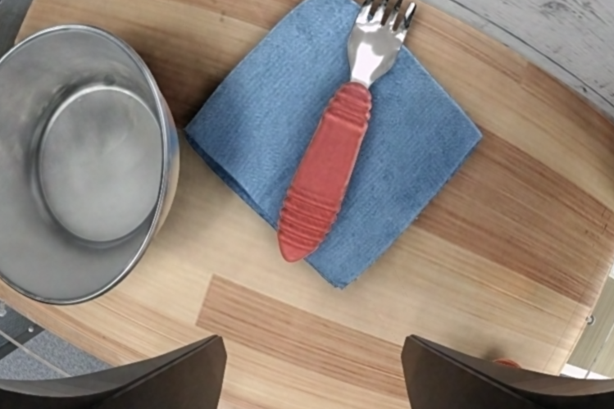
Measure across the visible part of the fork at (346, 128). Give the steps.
Real size ≈ 1.9 cm
Edges: (321, 118), (363, 135)
Size in pixels = sqrt((363 - 321)^2 + (135 - 118)^2) = 45 px
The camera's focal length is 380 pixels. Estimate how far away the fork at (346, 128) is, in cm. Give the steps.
Distance from the camera = focal length * real size / size in pixels = 380 * 1.9 / 45 = 16.0 cm
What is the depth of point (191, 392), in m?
0.08
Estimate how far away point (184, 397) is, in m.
0.08
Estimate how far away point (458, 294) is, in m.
0.19
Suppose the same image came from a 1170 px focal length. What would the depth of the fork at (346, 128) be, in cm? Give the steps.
Distance from the camera = focal length * real size / size in pixels = 1170 * 1.9 / 45 = 49.4 cm
